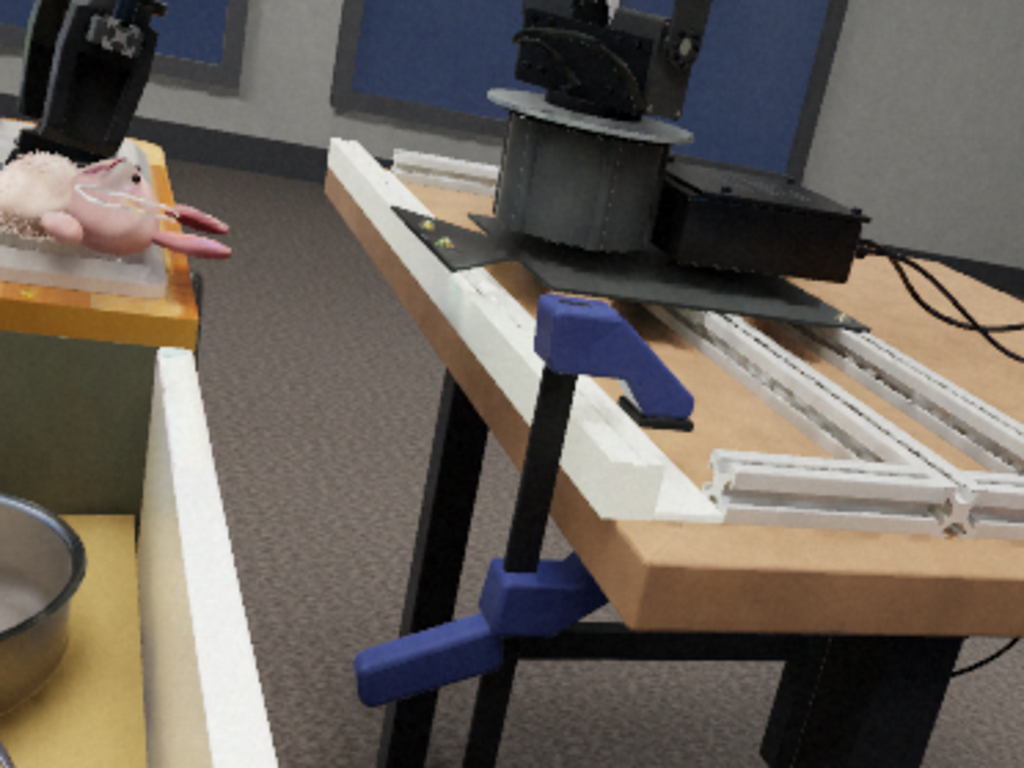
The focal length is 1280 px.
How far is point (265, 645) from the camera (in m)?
1.300
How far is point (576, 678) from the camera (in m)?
1.381
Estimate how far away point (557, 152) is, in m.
0.641
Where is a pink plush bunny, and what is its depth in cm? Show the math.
Location: (100, 202)
Endpoints: (93, 250), (100, 162)
Span in pixels = √((100 - 93)² + (250 - 162)²) = 88 px
Real span ≈ 3.3 cm
Depth = focal length · real span / span in pixels = 1280 · 3.3 / 88 = 48.0 cm
